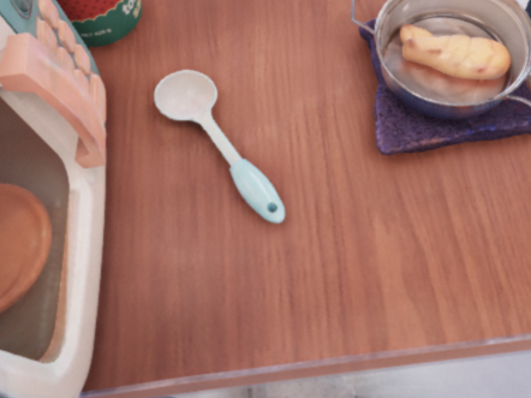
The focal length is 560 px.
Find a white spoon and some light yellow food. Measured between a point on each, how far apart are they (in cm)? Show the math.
White spoon: at (186, 93), depth ≈ 39.7 cm
Light yellow food: at (495, 60), depth ≈ 35.3 cm
Difference in the image plane ≈ 20.4 cm
Depth difference = 39.7 − 35.3 = 4.4 cm
Straight-line distance = √(difference in the image plane² + depth difference²) = √(20.4² + 4.4²) = 20.9 cm
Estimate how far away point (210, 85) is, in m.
0.390
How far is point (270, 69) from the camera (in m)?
0.405
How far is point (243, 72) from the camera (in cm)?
40.6
